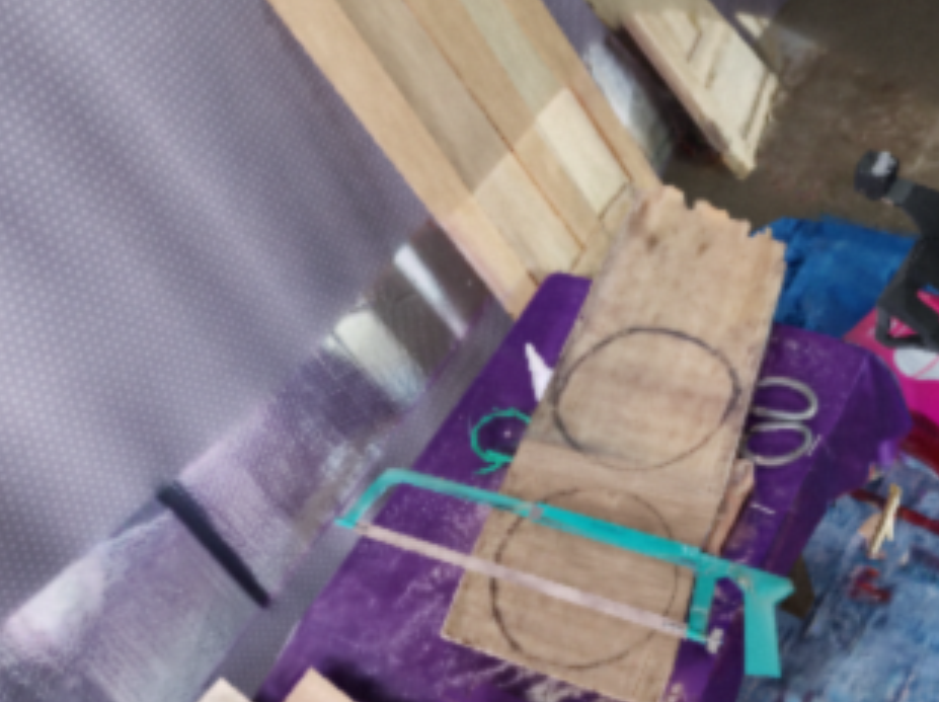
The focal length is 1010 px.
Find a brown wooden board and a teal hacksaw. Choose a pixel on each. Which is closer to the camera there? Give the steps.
Brown wooden board: pixel (682, 284), depth: about 120.2 cm
Teal hacksaw: pixel (761, 654), depth: about 90.7 cm
Comparison: 90.7 < 120.2
Closer: teal hacksaw
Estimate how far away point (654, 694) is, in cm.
91.8
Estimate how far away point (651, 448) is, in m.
1.076
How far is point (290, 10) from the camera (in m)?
1.396
